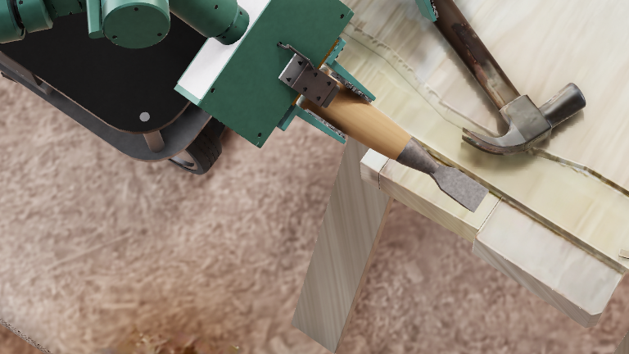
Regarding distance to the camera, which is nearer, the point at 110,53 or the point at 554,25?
the point at 554,25

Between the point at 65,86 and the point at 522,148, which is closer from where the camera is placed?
the point at 522,148

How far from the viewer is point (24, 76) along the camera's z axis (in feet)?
7.00

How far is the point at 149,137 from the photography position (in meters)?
2.05

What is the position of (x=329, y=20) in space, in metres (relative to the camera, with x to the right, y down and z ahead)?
(0.014, -0.140, 1.477)

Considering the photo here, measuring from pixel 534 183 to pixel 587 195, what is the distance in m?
0.05

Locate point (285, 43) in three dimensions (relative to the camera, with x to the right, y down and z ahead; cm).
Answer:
(-2.6, -11.8, 145.9)

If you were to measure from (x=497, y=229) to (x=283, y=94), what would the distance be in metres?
0.29

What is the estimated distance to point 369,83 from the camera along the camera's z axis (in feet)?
5.51

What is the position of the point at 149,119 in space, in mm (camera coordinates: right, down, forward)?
(-201, -70, 2012)

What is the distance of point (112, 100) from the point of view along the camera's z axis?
2.02 meters

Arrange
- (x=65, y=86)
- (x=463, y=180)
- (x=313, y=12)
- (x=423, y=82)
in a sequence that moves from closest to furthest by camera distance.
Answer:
(x=313, y=12) → (x=463, y=180) → (x=423, y=82) → (x=65, y=86)

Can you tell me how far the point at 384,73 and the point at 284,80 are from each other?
0.23 m

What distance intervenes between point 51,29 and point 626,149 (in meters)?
0.78

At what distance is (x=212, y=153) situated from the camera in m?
2.28

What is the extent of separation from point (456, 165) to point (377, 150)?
126 millimetres

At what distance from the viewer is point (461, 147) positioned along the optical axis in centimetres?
165.3

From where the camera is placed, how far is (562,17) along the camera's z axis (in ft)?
5.52

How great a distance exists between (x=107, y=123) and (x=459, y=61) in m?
0.53

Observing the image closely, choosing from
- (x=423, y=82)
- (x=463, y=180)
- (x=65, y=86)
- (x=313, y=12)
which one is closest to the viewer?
(x=313, y=12)

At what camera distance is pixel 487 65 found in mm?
1645

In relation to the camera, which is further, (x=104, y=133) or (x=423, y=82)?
(x=104, y=133)

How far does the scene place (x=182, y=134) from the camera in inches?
83.28
